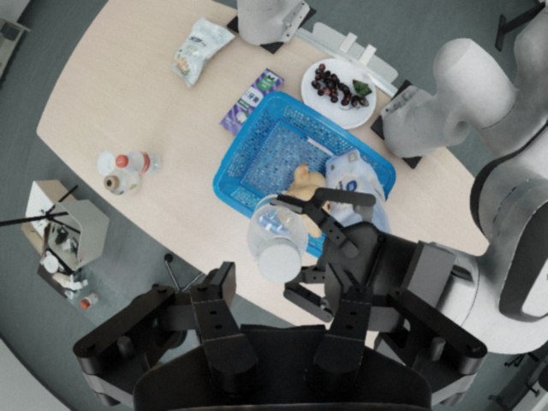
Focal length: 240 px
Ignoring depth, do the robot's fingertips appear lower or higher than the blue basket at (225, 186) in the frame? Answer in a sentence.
In the frame, the robot's fingertips appear lower than the blue basket at (225, 186).
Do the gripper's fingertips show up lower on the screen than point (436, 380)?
No.
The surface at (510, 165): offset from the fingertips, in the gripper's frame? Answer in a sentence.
You'd move 9.7 inches to the right, 3.3 inches up and 1.4 inches forward.
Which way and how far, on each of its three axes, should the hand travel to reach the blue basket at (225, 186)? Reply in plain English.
Looks like 4.7 inches to the left, 1.5 inches up and 16.1 inches forward.
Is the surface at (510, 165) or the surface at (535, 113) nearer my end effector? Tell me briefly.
Looks like the surface at (510, 165).
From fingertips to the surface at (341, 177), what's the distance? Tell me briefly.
Approximately 15.1 inches.
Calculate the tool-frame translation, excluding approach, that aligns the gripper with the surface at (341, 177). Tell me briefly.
Move 5.1 inches to the right and 2.3 inches up.
